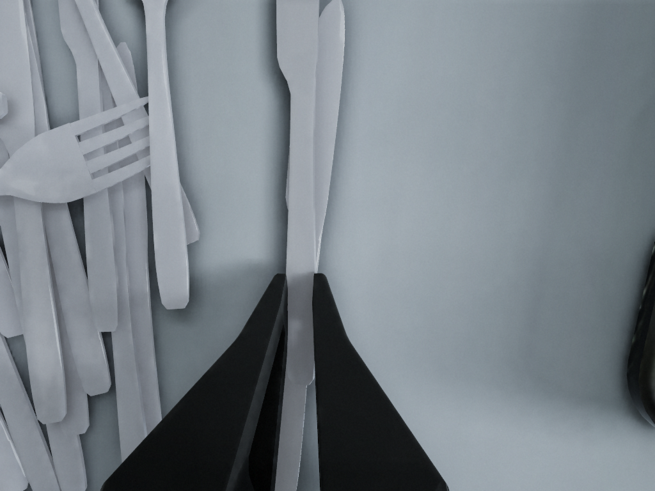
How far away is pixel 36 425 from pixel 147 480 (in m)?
0.119

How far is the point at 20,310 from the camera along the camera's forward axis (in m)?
0.151

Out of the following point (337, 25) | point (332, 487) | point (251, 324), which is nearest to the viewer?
point (332, 487)

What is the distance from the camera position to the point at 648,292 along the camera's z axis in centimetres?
15.0

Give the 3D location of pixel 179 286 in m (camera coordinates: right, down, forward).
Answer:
(-0.046, 0.013, 0.139)

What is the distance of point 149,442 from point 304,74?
0.349ft

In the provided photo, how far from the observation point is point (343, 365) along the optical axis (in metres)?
0.094

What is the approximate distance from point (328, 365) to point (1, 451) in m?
0.138

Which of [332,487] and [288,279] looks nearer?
[332,487]

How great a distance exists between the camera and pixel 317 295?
12.1 cm

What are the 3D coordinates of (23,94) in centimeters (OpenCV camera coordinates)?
(-9.9, -4.9, 14.7)

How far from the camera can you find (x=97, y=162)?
0.147 metres

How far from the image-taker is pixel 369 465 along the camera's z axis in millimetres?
72

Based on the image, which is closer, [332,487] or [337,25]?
[332,487]

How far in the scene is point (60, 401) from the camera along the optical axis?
0.492ft

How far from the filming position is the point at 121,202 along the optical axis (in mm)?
151
